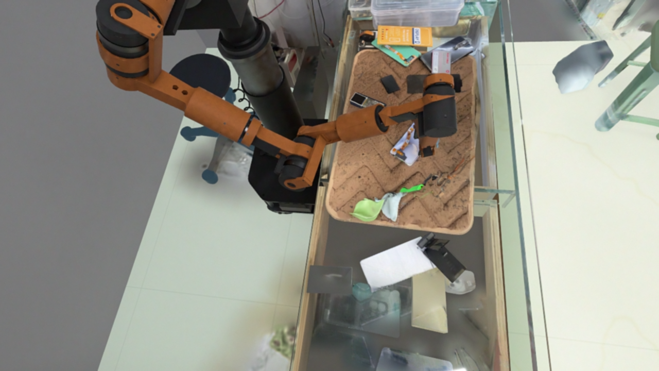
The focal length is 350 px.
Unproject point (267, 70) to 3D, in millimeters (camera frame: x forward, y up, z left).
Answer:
(1120, 363, 194)

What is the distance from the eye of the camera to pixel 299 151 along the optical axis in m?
0.740

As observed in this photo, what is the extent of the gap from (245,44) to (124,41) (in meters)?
0.500

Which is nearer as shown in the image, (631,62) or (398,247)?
(398,247)

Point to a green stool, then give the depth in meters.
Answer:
(613, 114), 1.855 meters

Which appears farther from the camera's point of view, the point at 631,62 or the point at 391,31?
the point at 631,62

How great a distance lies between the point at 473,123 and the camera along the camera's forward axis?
3.459 feet

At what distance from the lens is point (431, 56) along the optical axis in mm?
1167

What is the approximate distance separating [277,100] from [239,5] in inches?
16.42

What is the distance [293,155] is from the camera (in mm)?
744

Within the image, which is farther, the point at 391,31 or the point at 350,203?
the point at 391,31

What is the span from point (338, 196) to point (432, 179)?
27.0 cm

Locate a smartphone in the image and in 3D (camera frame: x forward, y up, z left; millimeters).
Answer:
(457, 52), at (1159, 435, -419)

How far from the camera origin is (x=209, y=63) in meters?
1.844

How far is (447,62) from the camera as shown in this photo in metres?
1.145

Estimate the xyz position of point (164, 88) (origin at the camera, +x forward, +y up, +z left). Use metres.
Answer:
(0.673, 0.184, 0.313)

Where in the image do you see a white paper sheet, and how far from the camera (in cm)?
(400, 269), 91.9 cm

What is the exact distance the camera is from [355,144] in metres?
1.085

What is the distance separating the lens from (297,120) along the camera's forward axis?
139.9cm

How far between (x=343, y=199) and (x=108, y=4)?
2.239ft
